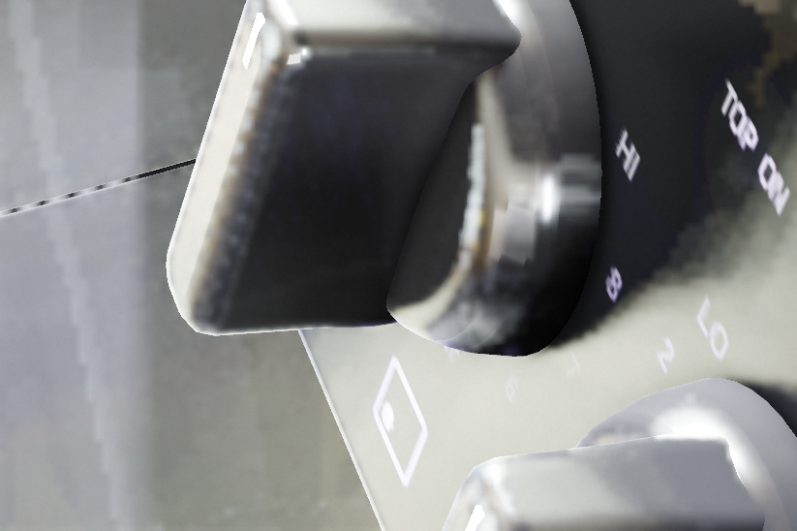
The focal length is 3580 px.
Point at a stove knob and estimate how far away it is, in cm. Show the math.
Position in the image: (434, 144)
Endpoints: (207, 123), (601, 152)
Size in the image = sqrt((601 - 207)**2 + (152 - 123)**2) = 395 px
Actual size ~ 4.6 cm
Distance = focal length * actual size / size in the image = 3580 * 4.6 / 395 = 41.7 cm
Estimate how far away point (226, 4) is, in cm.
56.4
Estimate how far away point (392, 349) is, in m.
0.471
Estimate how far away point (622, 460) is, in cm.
36.9
